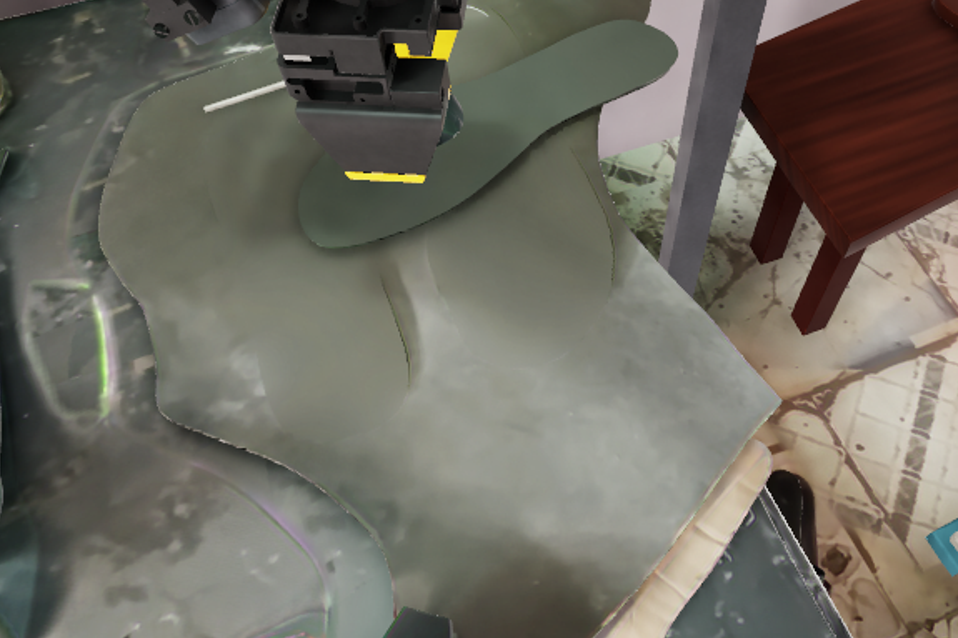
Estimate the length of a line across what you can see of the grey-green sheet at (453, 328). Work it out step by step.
Real size ≈ 22.5 cm
Opposite edges: (247, 451), (628, 226)
Size in pixels = √((628 - 247)² + (451 - 226)²) = 442 px
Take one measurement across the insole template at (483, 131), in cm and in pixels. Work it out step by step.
Real size ≈ 25.1 cm
Opposite edges: (301, 228), (666, 34)
Size in pixels = √((666 - 301)² + (228 - 34)²) = 413 px
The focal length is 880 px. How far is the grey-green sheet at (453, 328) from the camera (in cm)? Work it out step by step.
Depth = focal length · real size / size in pixels = 880 · 22.5 / 442 = 44.8 cm
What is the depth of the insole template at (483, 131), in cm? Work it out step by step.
Depth = focal length · real size / size in pixels = 880 · 25.1 / 413 = 53.5 cm
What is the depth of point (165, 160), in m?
0.50
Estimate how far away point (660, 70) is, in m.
0.53
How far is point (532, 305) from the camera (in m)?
0.45
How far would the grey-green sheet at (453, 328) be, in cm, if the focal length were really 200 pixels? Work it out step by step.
Depth = focal length · real size / size in pixels = 200 · 22.5 / 442 = 10.2 cm
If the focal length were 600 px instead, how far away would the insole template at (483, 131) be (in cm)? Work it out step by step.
Depth = focal length · real size / size in pixels = 600 · 25.1 / 413 = 36.5 cm
